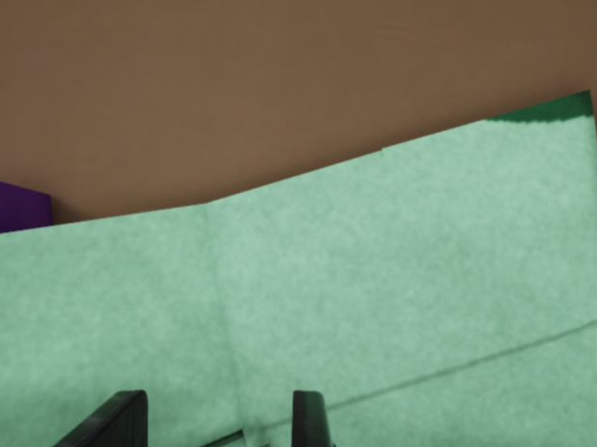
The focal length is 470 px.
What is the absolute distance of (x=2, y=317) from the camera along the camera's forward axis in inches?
5.24

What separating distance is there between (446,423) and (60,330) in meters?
0.128

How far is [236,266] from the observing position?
0.545ft

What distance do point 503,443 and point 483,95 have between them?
12.7 centimetres

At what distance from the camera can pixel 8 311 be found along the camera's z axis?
134 mm

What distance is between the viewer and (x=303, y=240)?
0.167 metres

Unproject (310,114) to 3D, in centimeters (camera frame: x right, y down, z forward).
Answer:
(0.5, -4.3, 18.4)

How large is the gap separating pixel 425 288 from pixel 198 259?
0.261 feet

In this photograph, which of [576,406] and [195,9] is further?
[195,9]

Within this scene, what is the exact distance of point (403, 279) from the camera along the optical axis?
0.164m

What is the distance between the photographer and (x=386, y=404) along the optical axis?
0.161 meters

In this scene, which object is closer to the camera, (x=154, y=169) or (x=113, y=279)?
(x=113, y=279)

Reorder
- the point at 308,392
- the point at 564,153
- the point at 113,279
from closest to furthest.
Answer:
the point at 308,392, the point at 113,279, the point at 564,153

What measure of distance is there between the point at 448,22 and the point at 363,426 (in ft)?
0.513

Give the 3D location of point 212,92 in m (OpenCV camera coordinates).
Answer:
(-0.034, -0.052, 0.185)

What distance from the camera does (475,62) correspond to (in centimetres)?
18.5

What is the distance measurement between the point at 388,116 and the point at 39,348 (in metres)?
0.144

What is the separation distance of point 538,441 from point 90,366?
14.8cm

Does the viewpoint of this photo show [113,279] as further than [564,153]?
No

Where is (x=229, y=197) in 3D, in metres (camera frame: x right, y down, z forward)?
(-0.025, -0.009, 0.171)

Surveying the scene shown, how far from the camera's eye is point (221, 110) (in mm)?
184

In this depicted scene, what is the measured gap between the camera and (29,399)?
13.3 cm

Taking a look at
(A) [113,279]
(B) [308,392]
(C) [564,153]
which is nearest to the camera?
(B) [308,392]
